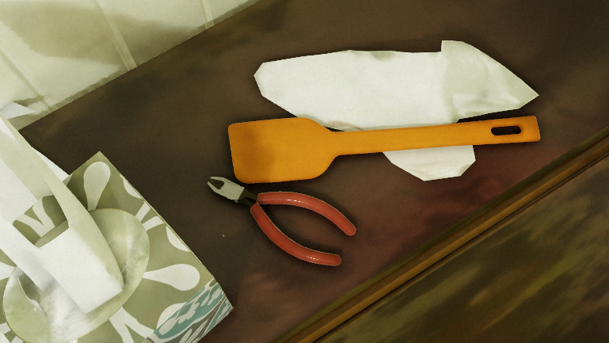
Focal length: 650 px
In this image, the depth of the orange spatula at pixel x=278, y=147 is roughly fifty-four centimetres.
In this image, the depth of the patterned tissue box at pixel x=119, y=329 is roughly thirty-seven centimetres.
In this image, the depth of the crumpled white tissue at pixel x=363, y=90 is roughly fifty-six centimetres.
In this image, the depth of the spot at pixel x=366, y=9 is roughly fifty-nine centimetres.
